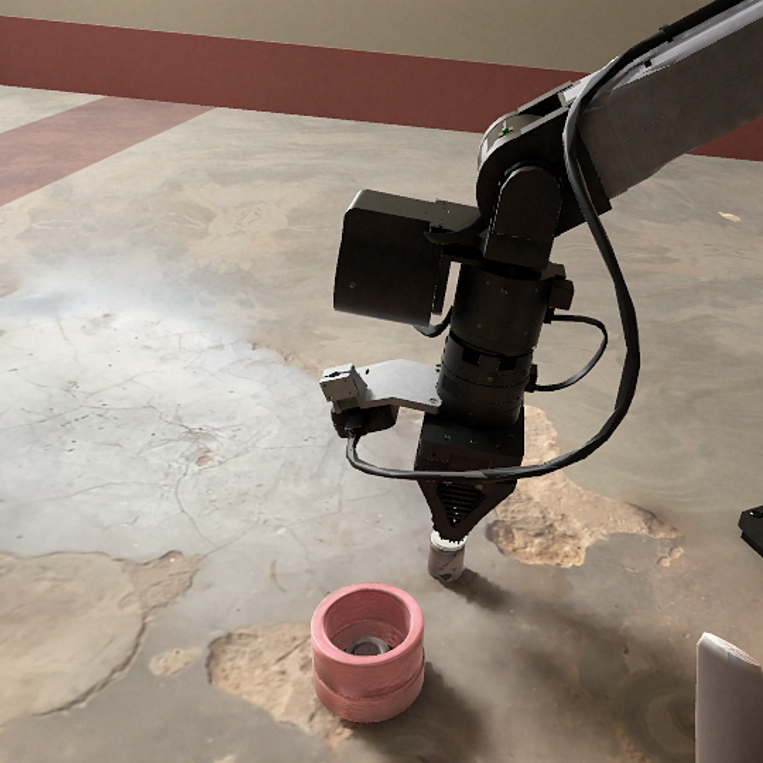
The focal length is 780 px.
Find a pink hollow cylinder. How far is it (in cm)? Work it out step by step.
Pixel: (397, 671)
Edge pixels: (367, 582), (367, 697)
Size in pixels = 697 - 582 = 115 px
Actual size ≈ 7.4 cm
Distance = focal length × actual size / size in pixels = 780 × 7.4 / 115 = 50.2 cm
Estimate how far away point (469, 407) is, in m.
0.49
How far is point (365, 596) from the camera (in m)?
0.51
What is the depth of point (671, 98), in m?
0.40
